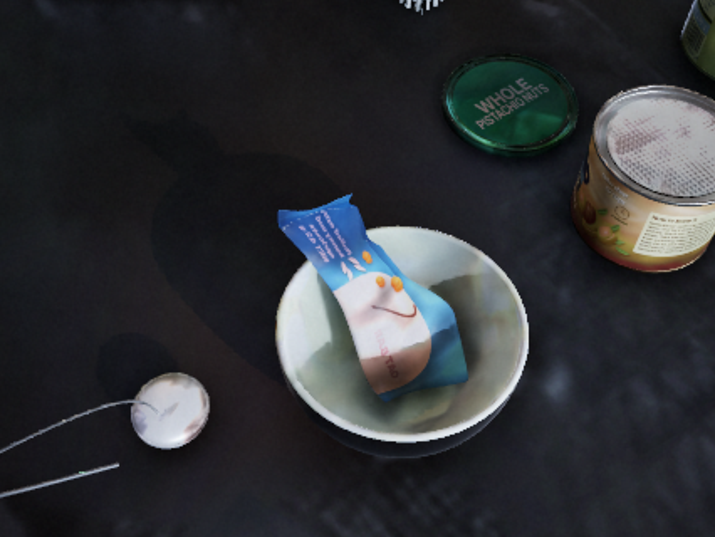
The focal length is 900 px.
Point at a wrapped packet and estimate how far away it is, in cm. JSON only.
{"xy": [415, 328], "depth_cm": 43.2}
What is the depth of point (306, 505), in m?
0.43
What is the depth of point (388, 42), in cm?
59.9
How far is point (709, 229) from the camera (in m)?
0.49
